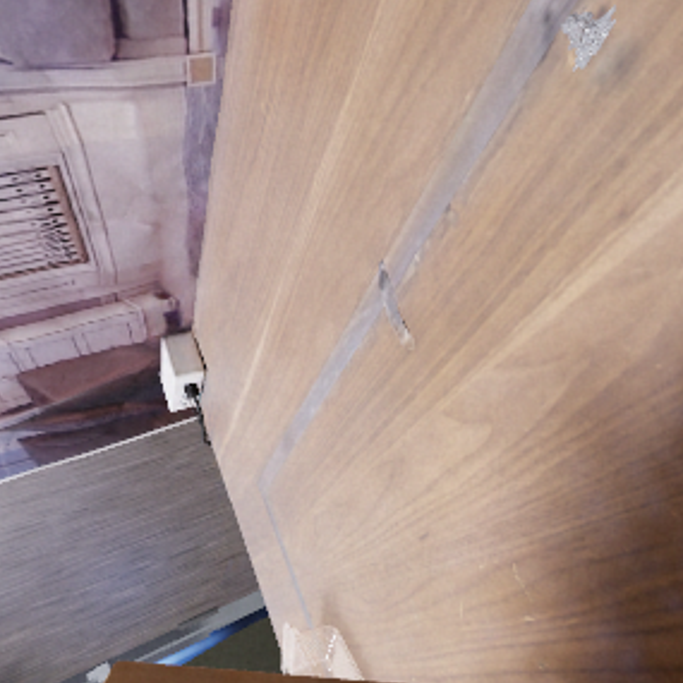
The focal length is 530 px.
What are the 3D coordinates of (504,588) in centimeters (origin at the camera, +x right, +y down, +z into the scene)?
(8.8, 13.0, 27.5)

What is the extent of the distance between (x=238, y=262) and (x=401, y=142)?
0.32 meters

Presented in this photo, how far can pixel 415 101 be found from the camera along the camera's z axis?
0.25m

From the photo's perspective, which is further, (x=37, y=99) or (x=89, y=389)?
(x=89, y=389)

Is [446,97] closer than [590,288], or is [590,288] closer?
[590,288]

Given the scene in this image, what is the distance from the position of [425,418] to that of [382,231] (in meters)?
0.11

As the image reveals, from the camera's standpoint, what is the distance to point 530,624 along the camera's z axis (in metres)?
0.26

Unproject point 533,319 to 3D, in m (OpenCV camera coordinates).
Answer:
(0.081, -0.009, 0.217)

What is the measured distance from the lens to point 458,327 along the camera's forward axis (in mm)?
262

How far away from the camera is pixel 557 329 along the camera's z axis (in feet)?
0.68

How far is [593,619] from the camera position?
0.22 meters

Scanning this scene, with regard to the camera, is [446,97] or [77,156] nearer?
[446,97]

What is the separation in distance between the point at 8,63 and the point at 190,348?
1.526ft

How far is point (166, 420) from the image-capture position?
107.5cm

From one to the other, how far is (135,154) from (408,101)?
0.34 m

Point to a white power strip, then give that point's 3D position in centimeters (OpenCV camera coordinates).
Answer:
(180, 360), at (-22.8, 2.7, 80.1)

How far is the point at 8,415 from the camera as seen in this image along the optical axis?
0.82 meters

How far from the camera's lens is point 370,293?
1.091 ft
